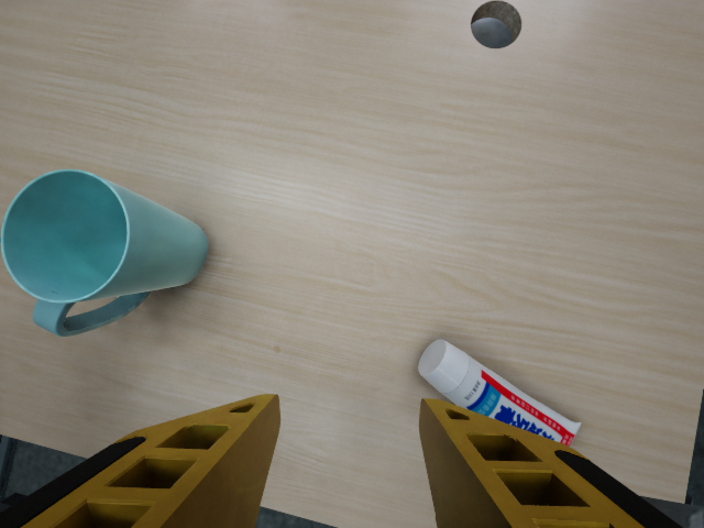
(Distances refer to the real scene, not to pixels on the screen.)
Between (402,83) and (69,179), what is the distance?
0.955ft

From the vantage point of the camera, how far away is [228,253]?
269 mm

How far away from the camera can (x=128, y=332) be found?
27.0 cm

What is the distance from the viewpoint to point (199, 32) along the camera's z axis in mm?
283

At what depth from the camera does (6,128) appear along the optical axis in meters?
0.287

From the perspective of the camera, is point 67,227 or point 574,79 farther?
point 574,79

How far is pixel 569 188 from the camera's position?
258 mm

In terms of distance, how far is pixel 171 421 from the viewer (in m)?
0.065

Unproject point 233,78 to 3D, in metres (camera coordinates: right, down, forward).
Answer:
(-0.125, -0.195, 0.278)

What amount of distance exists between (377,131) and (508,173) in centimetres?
13.7

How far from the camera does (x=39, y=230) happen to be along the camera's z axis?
191mm

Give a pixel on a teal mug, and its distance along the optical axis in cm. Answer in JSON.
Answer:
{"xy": [58, 242], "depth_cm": 20.3}

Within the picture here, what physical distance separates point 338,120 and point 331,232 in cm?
11.6

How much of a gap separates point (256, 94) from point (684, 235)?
1.454ft

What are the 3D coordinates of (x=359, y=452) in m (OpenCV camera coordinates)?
(0.007, 0.182, 0.254)

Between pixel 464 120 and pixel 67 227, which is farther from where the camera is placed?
pixel 464 120

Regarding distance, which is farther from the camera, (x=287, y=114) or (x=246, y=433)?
(x=287, y=114)

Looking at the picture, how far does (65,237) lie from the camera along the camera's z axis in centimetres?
20.7
